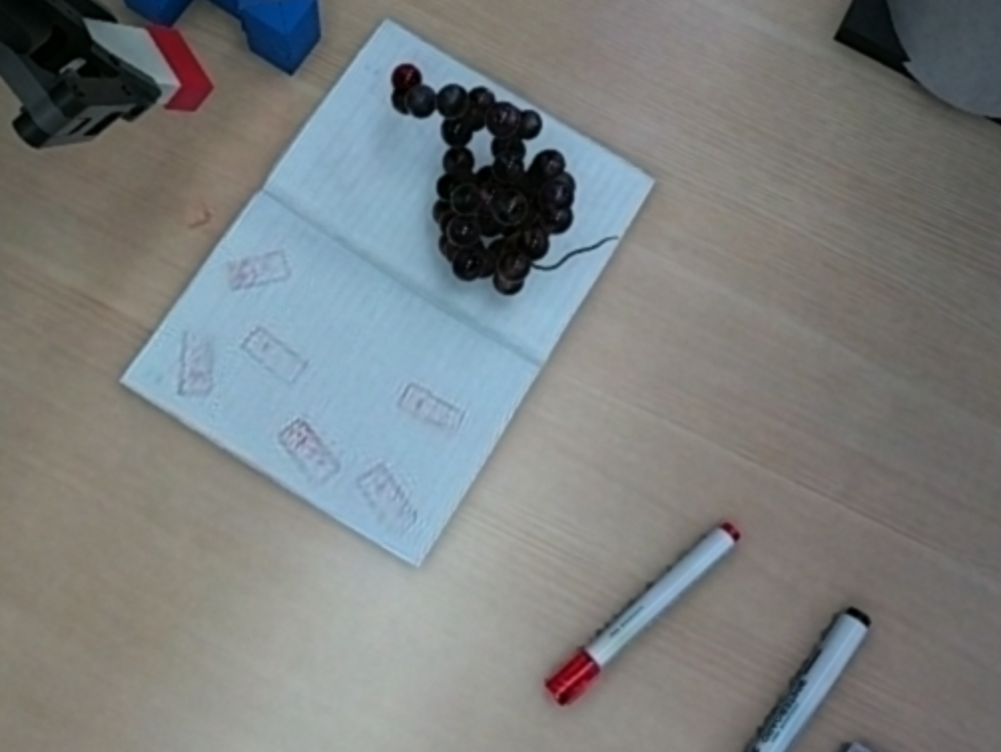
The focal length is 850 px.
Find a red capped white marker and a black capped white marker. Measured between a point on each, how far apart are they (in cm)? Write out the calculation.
Red capped white marker: at (607, 645), depth ≈ 47.6 cm
Black capped white marker: at (840, 641), depth ≈ 48.1 cm
Gap across the image ≈ 13.4 cm
Depth gap = 48.1 - 47.6 = 0.5 cm
Total distance = √(gap across the image² + depth gap²) = √(13.4² + 0.5²) = 13.4 cm
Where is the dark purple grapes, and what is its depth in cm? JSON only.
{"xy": [505, 196], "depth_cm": 47.2}
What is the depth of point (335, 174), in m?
0.539
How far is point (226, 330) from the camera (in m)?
0.515
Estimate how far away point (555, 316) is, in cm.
52.5
